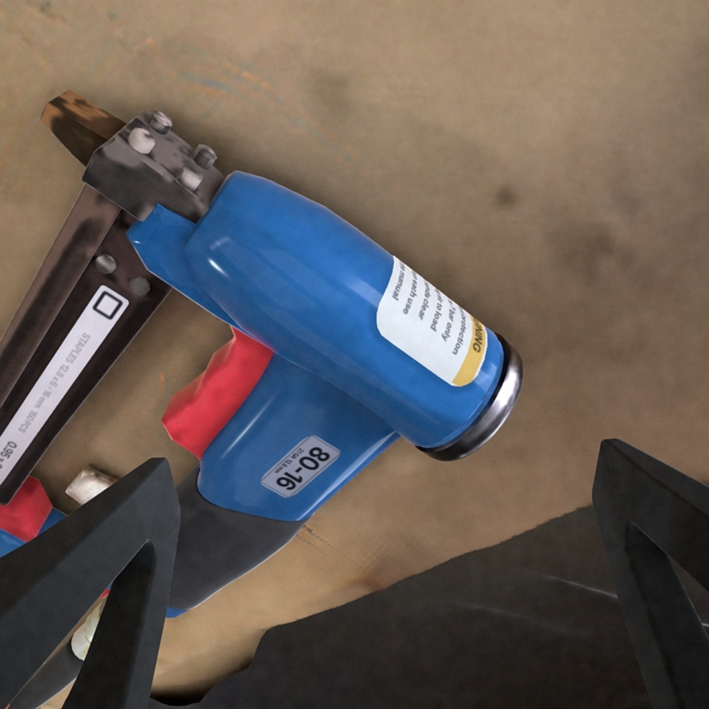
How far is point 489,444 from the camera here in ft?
0.786

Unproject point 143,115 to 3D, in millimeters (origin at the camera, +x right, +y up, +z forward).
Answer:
(-52, 59, 162)

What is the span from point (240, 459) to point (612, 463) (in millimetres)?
122

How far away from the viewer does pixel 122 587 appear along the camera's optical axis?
0.343ft

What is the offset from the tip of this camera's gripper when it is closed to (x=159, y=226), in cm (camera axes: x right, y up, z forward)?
(-5.3, 5.3, 4.0)

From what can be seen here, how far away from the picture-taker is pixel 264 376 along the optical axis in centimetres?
18.7

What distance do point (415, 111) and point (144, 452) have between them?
155 mm

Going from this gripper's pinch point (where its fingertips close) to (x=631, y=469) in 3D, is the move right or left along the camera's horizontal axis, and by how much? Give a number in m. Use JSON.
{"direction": "right", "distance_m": 0.037}

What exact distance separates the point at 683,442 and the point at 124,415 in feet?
0.663

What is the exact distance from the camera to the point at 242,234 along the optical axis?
155 mm

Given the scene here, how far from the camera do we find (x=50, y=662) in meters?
0.302

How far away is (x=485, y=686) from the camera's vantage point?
1.027 ft

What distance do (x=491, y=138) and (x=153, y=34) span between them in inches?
3.56

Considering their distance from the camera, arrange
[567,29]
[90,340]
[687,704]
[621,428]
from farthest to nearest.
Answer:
[621,428] > [90,340] > [567,29] > [687,704]

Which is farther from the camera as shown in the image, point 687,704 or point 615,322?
point 615,322

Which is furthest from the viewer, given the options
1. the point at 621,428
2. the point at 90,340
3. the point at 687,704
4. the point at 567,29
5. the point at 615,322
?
the point at 621,428

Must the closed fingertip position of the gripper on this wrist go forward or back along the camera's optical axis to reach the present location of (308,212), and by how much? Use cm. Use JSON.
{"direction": "forward", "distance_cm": 4.4}

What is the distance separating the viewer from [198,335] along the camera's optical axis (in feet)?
0.699

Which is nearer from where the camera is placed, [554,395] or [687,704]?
[687,704]

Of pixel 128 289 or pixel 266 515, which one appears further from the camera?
pixel 266 515

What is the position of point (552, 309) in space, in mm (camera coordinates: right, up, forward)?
(62, 14, 207)

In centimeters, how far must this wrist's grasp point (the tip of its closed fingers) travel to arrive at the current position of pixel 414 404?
5.8

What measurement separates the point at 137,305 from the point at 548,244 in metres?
0.119

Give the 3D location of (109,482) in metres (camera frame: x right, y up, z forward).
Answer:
(-0.092, -0.048, 0.246)

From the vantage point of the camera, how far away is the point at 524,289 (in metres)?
0.202

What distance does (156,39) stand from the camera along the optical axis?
0.163m

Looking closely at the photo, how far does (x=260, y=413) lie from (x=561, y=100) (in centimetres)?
11.8
